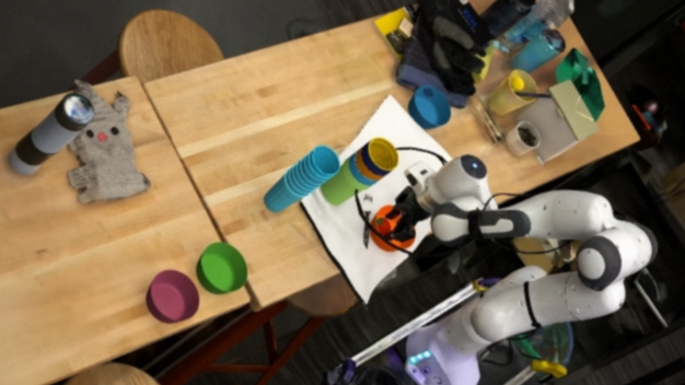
The range from the camera to the magenta bowl at (164, 302) is 3.41 m.
The range from the camera to the water bottle at (23, 159) is 3.30 m.
The range from the camera to the spot at pixel (547, 181) is 4.31 m.
The range from the camera to the white cloth at (328, 221) is 3.78 m.
